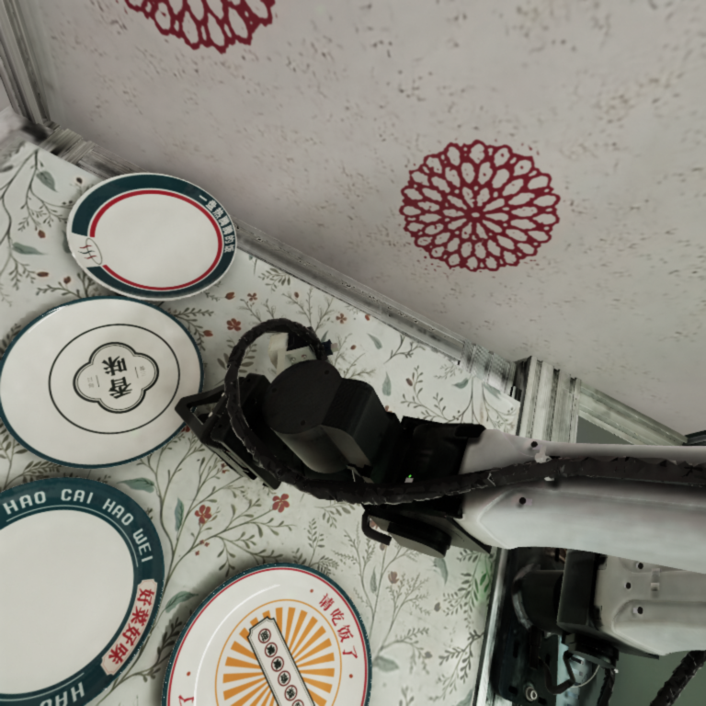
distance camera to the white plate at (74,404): 42.3 cm
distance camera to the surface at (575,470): 22.0 cm
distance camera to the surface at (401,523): 29.2 cm
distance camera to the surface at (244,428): 28.6 cm
